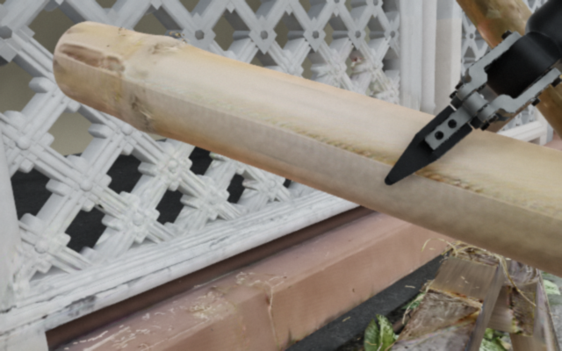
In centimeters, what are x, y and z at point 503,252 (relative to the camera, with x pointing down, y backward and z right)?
(4.9, -30.8, 14.2)

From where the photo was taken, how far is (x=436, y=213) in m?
0.310

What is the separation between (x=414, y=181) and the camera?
1.011ft

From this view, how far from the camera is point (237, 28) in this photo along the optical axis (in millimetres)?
854

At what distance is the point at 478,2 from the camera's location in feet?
2.703

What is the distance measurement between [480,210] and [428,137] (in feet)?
0.181

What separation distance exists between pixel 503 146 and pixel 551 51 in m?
0.061

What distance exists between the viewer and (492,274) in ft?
1.617

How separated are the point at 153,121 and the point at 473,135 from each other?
24.0 centimetres

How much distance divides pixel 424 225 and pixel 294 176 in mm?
98

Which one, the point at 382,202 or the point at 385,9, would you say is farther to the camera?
the point at 385,9

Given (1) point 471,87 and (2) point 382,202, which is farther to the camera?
(2) point 382,202

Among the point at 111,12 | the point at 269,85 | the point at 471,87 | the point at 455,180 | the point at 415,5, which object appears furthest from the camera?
the point at 415,5

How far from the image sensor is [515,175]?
291mm

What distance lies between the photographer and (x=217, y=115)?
358mm

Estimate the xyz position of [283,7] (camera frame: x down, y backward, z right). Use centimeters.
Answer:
(-30.8, -88.6, 0.4)

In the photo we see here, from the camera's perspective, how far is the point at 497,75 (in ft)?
0.974
